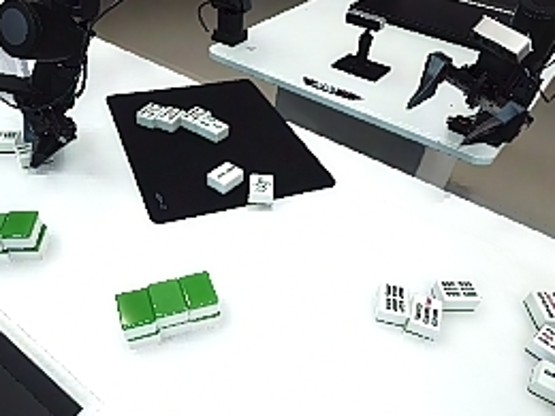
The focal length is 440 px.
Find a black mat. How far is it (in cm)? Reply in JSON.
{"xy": [163, 190], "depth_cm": 63.4}
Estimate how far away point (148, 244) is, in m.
0.567
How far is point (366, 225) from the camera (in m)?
0.620
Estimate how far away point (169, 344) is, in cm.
46.8
